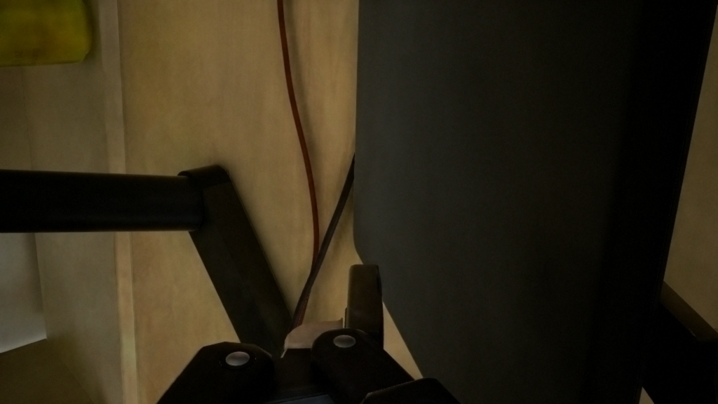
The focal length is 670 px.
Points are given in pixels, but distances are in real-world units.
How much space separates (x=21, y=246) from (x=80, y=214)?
52.5 centimetres

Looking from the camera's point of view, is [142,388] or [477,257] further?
[142,388]

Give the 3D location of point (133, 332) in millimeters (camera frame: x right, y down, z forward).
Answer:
(-241, 140, 721)

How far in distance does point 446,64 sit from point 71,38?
0.459 metres

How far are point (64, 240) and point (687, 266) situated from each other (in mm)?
699

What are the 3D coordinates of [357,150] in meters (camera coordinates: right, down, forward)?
(-0.001, -0.028, 0.369)

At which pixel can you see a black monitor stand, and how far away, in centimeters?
(207, 204), 48.6 centimeters

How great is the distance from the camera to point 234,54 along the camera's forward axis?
47.0 centimetres

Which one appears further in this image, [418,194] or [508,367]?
[418,194]

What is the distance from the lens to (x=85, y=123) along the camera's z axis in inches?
25.81

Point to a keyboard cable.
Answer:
[308,282]

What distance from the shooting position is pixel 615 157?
5.28 inches

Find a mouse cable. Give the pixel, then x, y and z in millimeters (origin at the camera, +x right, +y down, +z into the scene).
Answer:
[288, 73], at (-43, -78, 412)

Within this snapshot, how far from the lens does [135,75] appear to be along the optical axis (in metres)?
0.591

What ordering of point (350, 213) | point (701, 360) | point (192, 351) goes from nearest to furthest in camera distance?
point (701, 360), point (350, 213), point (192, 351)

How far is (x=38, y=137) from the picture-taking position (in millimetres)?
776

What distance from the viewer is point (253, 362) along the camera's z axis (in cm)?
11.3

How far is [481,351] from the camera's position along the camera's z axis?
0.683ft

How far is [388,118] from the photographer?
0.992ft

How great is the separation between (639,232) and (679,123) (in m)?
0.023
